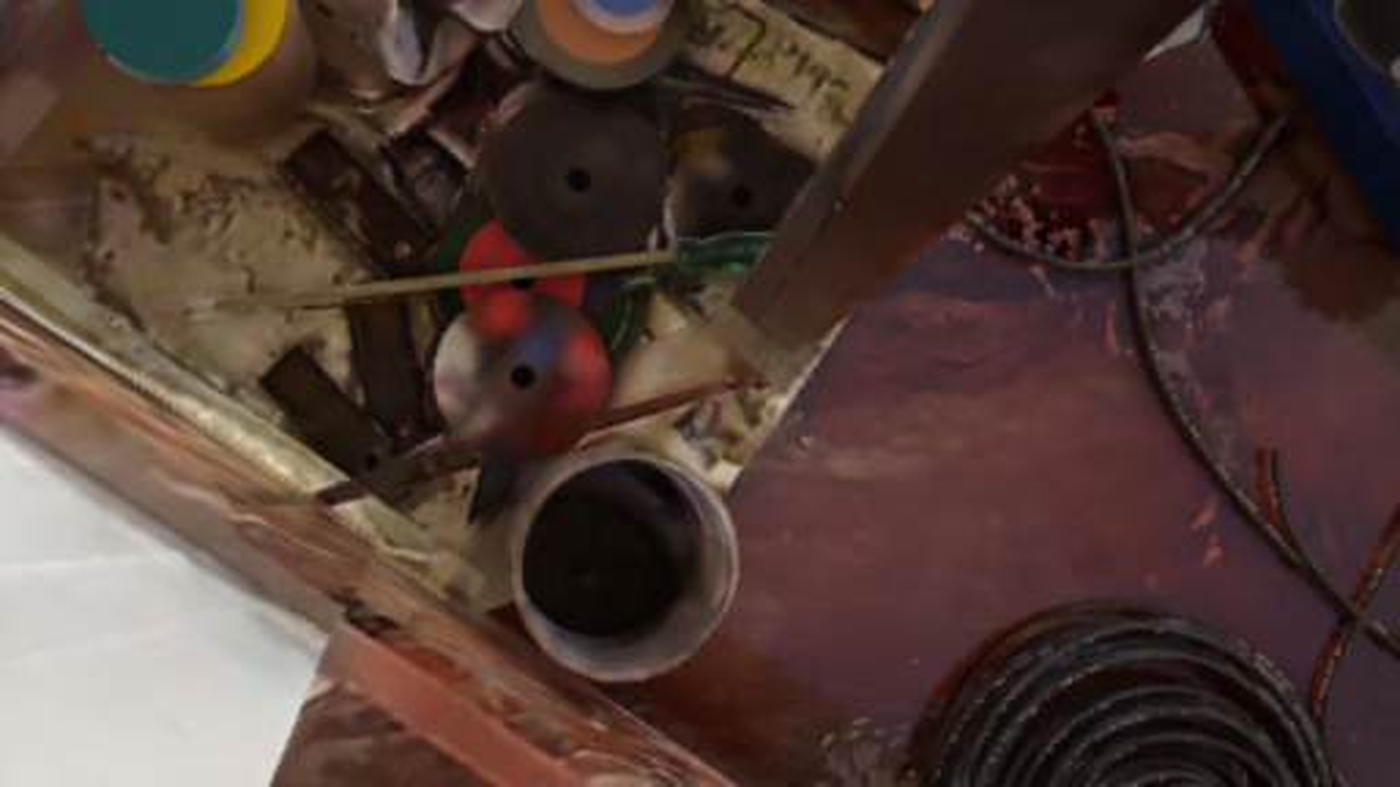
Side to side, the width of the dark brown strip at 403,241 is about 0.033 m.
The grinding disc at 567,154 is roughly 0.103 m across.
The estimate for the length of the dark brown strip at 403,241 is 0.090 m.
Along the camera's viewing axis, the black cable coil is 0.799 m out.
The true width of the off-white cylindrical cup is 0.120 m.
